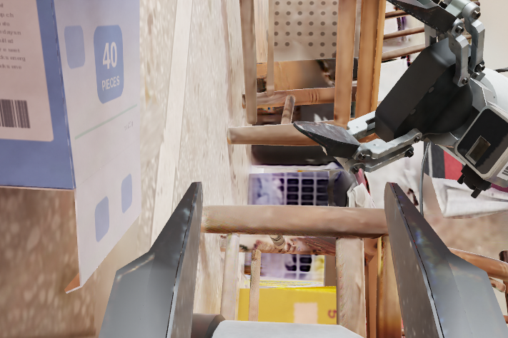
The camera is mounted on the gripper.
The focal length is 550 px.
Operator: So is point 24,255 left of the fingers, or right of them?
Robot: left
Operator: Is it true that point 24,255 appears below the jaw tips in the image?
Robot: Yes
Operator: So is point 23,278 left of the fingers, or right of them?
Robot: left
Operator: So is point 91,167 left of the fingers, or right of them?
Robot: left
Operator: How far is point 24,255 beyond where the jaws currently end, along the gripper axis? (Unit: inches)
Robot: 5.1
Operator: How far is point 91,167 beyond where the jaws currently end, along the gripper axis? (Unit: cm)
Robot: 12.7
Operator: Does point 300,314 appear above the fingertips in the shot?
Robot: No
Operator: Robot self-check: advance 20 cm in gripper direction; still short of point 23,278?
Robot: No
